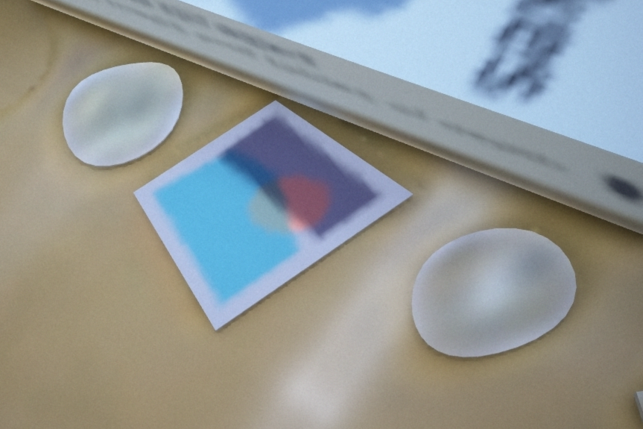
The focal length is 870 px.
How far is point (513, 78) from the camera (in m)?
0.223
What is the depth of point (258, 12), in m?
0.248
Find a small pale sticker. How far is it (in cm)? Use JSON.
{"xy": [132, 109], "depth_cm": 28.6}
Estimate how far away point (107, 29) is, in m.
0.303
